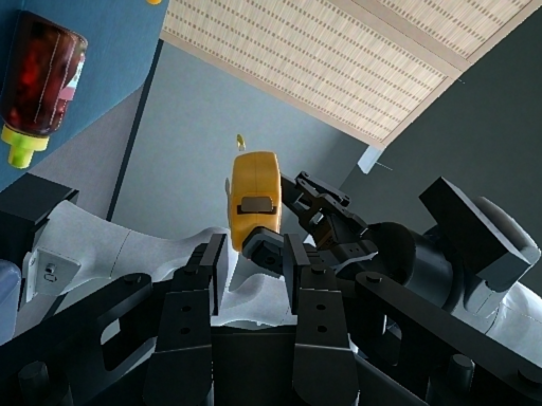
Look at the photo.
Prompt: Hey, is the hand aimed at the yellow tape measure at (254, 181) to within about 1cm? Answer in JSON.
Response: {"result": false}

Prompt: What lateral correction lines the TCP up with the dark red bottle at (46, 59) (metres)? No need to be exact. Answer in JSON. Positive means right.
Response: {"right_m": -0.21}

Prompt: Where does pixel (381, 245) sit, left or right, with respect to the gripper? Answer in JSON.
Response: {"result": "right"}

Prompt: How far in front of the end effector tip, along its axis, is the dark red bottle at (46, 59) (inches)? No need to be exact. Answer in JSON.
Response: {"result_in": 8}

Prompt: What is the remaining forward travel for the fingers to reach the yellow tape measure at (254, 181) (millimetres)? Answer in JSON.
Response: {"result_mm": 41}

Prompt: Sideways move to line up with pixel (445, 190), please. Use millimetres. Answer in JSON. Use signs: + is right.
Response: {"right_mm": 153}

